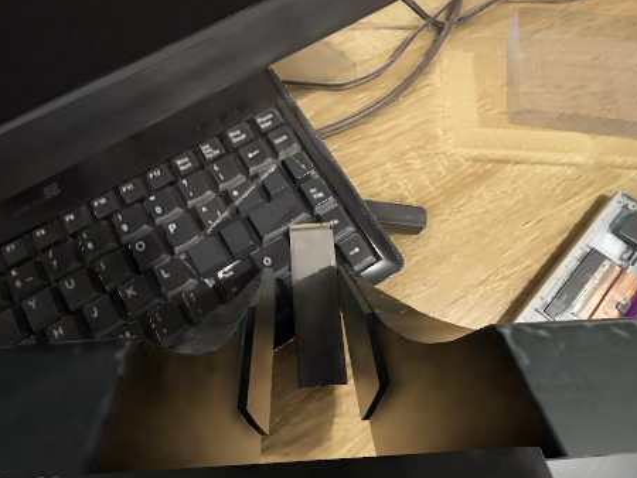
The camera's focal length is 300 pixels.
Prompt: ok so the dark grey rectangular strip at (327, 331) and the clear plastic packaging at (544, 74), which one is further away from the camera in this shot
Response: The clear plastic packaging, it's more distant.

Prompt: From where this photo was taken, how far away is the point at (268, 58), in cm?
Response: The depth is 9.7 cm.

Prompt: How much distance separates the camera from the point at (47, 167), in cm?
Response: Around 8.2 cm.

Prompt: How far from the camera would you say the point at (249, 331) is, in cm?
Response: Around 8.7 cm.

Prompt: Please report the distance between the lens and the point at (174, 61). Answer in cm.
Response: Depth: 8.3 cm.

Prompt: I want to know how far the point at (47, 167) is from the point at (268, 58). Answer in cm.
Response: Approximately 7.3 cm.

